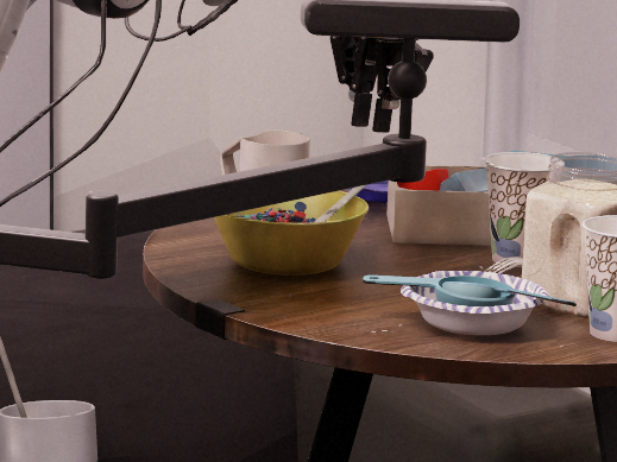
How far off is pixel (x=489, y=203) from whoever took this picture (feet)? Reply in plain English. The camera's distance to pixel (x=489, y=203) comes out to 10.4 feet.
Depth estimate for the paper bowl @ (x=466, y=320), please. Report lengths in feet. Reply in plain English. From where the picture was taken, the paper bowl @ (x=466, y=320) is about 9.4 feet away.
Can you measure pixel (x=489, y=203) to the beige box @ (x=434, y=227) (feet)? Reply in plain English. From pixel (x=489, y=203) to the beige box @ (x=434, y=227) it is 0.3 feet.
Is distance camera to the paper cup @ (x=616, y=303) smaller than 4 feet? nope
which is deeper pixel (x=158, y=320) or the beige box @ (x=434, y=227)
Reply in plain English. Depth comparison of pixel (x=158, y=320) and the beige box @ (x=434, y=227): the farther is pixel (x=158, y=320).
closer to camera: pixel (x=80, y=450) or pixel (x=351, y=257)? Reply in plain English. Of pixel (x=80, y=450) and pixel (x=351, y=257), the camera is closer to pixel (x=351, y=257).
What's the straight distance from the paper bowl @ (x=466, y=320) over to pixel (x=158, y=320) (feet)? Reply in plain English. Pixel (x=158, y=320) lies at a distance from the paper bowl @ (x=466, y=320) of about 5.0 feet.
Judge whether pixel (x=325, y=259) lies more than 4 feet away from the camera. yep
